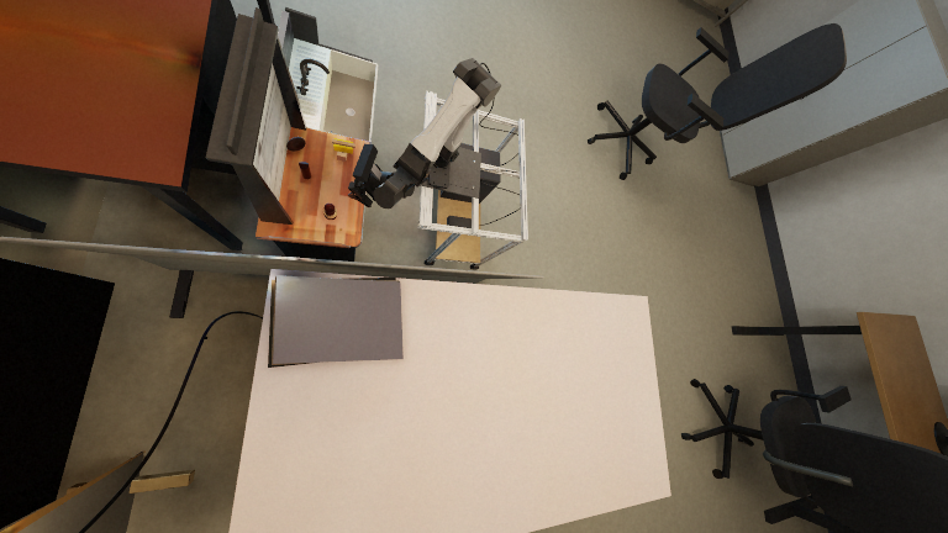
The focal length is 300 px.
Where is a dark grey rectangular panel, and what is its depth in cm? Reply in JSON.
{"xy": [370, 327], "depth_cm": 80.5}
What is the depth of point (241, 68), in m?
0.641
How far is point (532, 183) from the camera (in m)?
2.021
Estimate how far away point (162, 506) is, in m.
1.095
